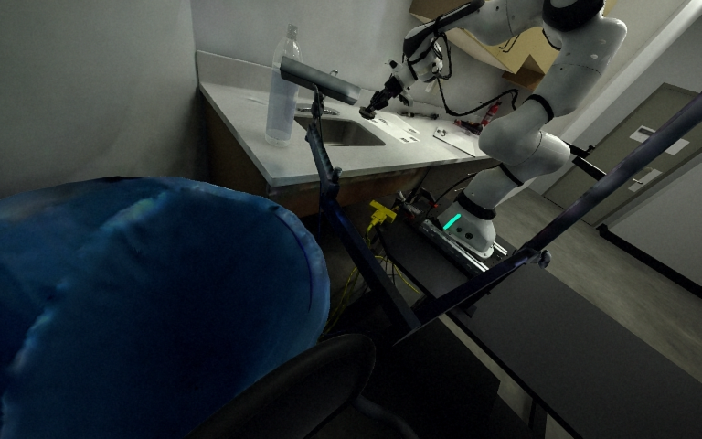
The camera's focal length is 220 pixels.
Give me the depth of the white board at pixel (x=461, y=142). Report lengths in cm. No need to be exact.
160 centimetres.
Compute the depth of the clear bottle at pixel (x=276, y=132) in camera coordinates. Report lengths in cm. No need to be exact.
63 centimetres.
Using depth, how far is the white paper at pixel (x=397, y=133) from the spot at (x=409, y=235) (cm)? No need to be exact.
68 centimetres.
What is the distance between the white board at pixel (x=461, y=142) and the clear bottle at pixel (x=276, y=132), measured point to point (cm)? No need to be exact.
143 centimetres.
Depth comparison between the white paper at pixel (x=397, y=133) and the spot at (x=409, y=235): which is farther?
The white paper at pixel (x=397, y=133).
